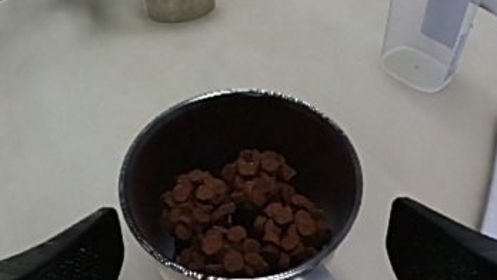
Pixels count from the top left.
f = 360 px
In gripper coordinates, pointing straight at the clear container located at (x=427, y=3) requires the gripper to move up.
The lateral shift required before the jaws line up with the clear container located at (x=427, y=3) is 12.4 cm right.
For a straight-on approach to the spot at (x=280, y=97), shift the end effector 1.0 cm right and 3.8 cm up.
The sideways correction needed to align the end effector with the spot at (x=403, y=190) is 9.2 cm right.
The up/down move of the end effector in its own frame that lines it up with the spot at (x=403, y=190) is 2.5 cm down.
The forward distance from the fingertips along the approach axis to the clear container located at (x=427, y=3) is 13.4 cm.
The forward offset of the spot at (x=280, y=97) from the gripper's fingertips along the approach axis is 3.5 cm.
